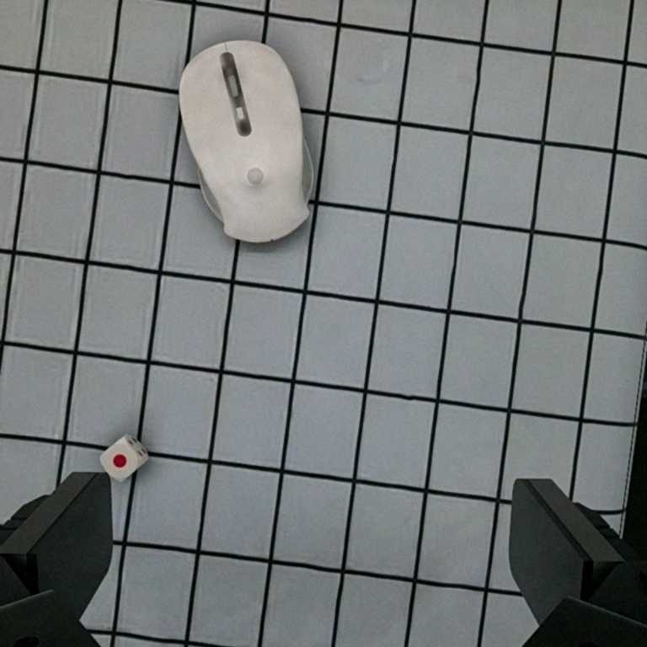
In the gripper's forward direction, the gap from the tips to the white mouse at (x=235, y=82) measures 7.6 inches.
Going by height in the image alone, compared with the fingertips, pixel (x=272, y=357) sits higher.
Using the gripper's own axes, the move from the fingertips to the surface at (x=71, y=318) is 5.0 inches left, 0.5 inches up and 8.0 inches forward.
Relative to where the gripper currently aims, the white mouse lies 1.5 inches left and 5.0 inches up.
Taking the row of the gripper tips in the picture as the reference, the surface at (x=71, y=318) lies above it.
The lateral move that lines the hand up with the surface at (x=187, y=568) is 2.6 inches left.
